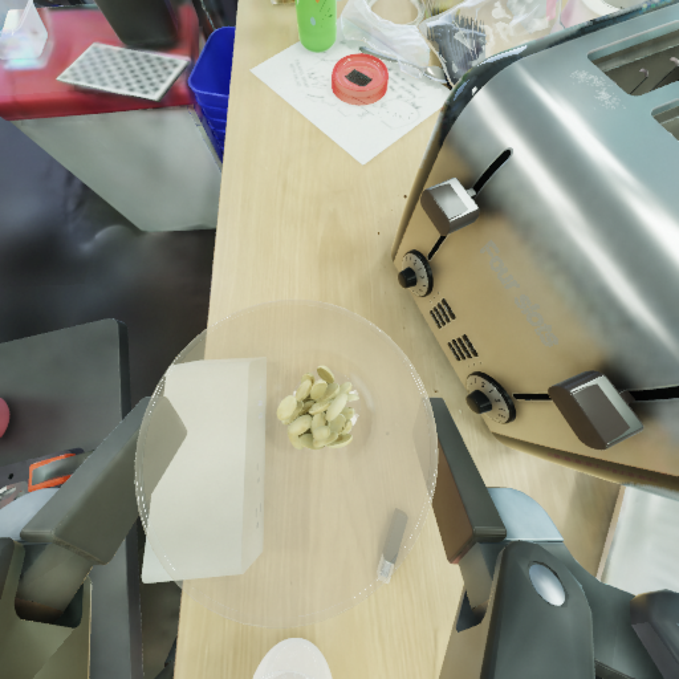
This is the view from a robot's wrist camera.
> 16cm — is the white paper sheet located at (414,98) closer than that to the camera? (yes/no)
No
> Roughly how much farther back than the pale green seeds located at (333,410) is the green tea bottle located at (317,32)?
23.5cm
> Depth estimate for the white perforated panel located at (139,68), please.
61.7cm
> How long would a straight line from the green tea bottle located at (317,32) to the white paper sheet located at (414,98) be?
19.3cm
